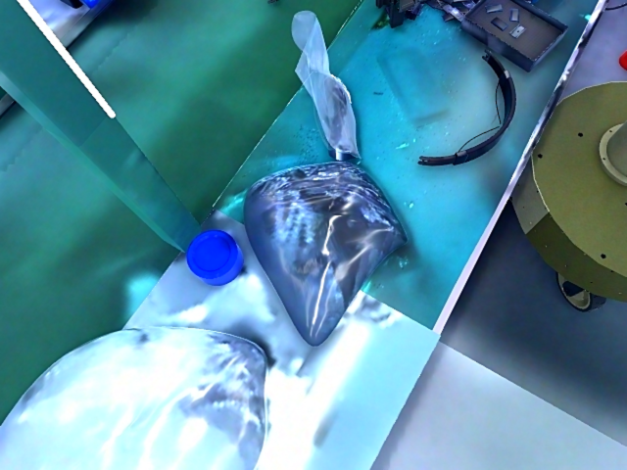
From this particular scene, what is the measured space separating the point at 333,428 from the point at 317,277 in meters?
0.198

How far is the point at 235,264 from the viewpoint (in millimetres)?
655

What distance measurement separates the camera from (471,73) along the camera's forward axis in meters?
0.789

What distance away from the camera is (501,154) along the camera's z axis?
2.394 ft

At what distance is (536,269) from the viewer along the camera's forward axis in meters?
1.461

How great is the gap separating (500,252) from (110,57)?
4.036 feet

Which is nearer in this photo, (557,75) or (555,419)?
(557,75)

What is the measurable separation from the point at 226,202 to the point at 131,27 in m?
0.428

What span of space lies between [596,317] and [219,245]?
1.257m

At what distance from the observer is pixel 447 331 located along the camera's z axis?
1.409 meters

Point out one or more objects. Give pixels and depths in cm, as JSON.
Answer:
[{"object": "black headband", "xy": [432, 162], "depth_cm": 70.9}, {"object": "dark grey tray", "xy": [528, 53], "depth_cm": 77.8}]

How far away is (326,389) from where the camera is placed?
0.620m

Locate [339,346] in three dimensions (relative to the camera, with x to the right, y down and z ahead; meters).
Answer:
(0.036, 0.154, 0.639)

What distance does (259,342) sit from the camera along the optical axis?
648 mm

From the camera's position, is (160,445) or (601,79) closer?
(160,445)

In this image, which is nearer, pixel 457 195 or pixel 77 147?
pixel 77 147

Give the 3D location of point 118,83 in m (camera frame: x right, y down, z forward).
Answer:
(-0.353, -0.273, 0.831)

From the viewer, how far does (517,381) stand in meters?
1.345
